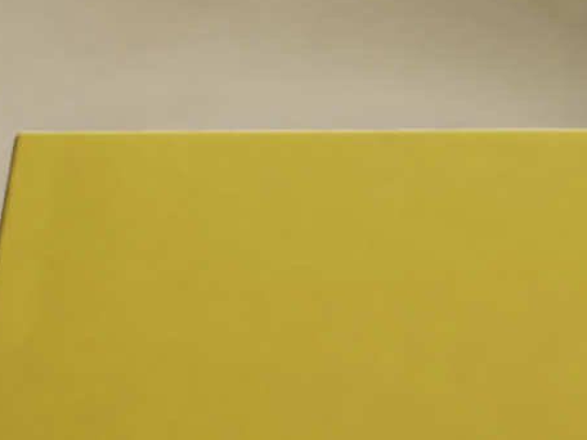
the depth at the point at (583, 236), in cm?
8.2 centimetres
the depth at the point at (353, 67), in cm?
16.0 centimetres
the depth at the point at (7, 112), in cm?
15.3 centimetres
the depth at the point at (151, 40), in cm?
15.8 centimetres
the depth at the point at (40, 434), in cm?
7.8 centimetres
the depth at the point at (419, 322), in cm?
8.0 centimetres
